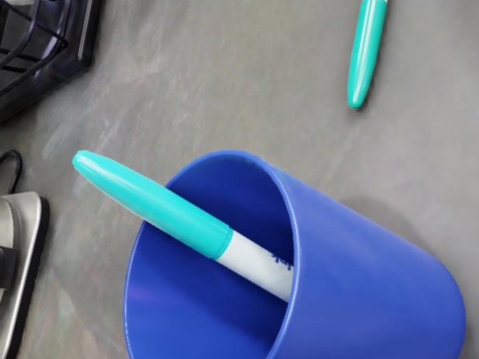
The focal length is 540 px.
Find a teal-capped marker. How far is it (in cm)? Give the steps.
Location: (237, 251)
Edges: (249, 280), (267, 250)
Apparent size = √((267 - 249)² + (280 - 250)²) = 35 px
Actual size ≈ 1.1 cm
Distance from the camera = focal length · actual size / apparent size = 540 · 1.1 / 35 = 17.0 cm
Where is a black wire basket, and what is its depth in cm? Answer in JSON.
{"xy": [57, 47], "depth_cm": 50.2}
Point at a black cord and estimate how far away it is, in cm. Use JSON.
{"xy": [0, 159], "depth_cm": 61.9}
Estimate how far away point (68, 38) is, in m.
0.528
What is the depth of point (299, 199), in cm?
13.9
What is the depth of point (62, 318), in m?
0.424
